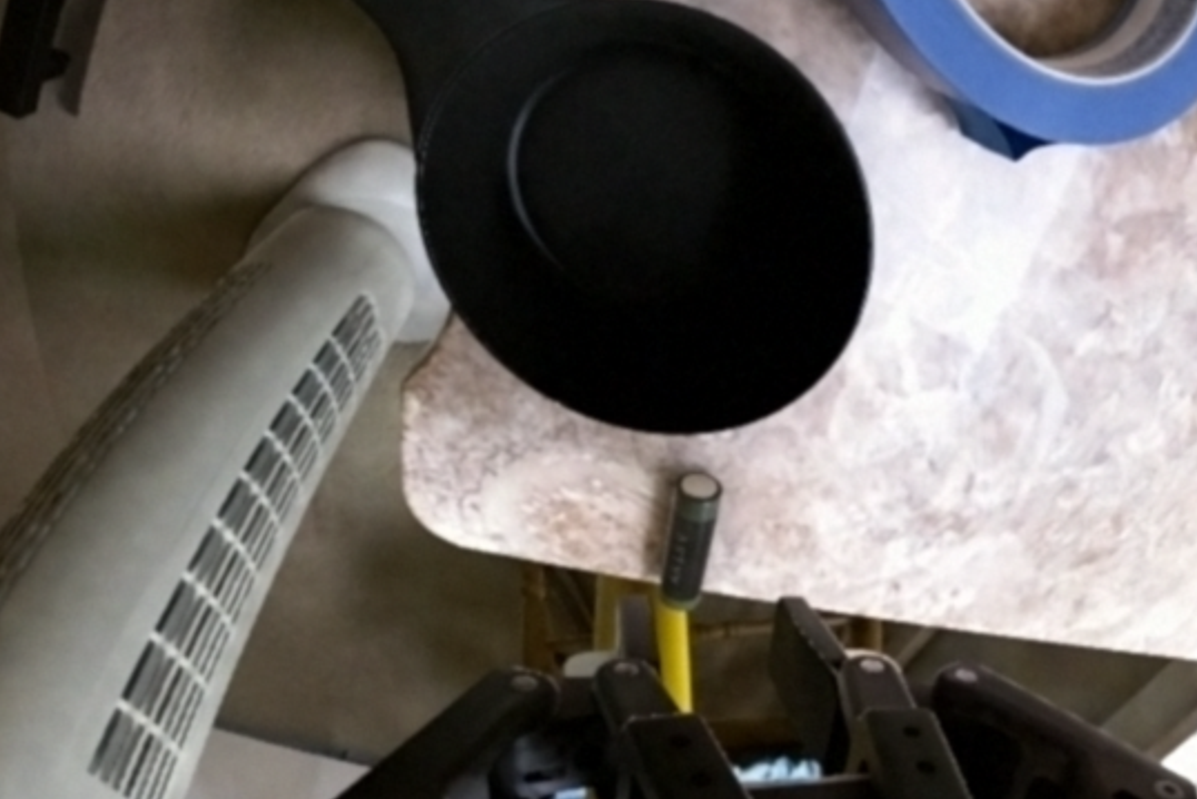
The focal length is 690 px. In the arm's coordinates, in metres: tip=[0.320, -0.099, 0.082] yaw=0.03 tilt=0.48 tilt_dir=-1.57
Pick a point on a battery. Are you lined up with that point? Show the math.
Battery: pixel (675, 595)
Where the gripper would land: (693, 522)
Error right in the image ≈ -0.001 m
Error up in the image ≈ -0.033 m
Image right, in the arm's axes = (cos(yaw), sin(yaw)) = (cos(0.03), sin(0.03)) = (1.000, 0.030)
Image up, in the arm's axes = (-sin(yaw), cos(yaw)) = (-0.030, 1.000)
Move = error right × image right + error up × image up = -0.001 × (1.000, 0.030) + (-0.033) × (-0.030, 1.000) = (0.000, -0.033) m
Target = tip + move = (0.320, -0.099) + (0.000, -0.033) = (0.320, -0.132) m
Length of the move = √(0.000² + (-0.033)²) = 0.033 m
Lined up (within 0.02 m)? 0.033 ≥ 0.02, so no
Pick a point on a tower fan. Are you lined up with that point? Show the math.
Tower fan: pixel (12, 746)
Where the gripper would land: (693, 522)
Error right in the image ≈ -0.265 m
Error up in the image ≈ -0.087 m
Image right, in the arm's axes = (cos(yaw), sin(yaw)) = (cos(0.03), sin(0.03)) = (1.000, 0.030)
Image up, in the arm's axes = (-sin(yaw), cos(yaw)) = (-0.030, 1.000)
Move = error right × image right + error up × image up = -0.265 × (1.000, 0.030) + (-0.087) × (-0.030, 1.000) = (-0.262, -0.095) m
Target = tip + move = (0.320, -0.099) + (-0.262, -0.095) = (0.058, -0.194) m
Length of the move = √((-0.262)² + (-0.095)²) = 0.279 m
Lined up (within 0.02 m)? 0.279 ≥ 0.02, so no
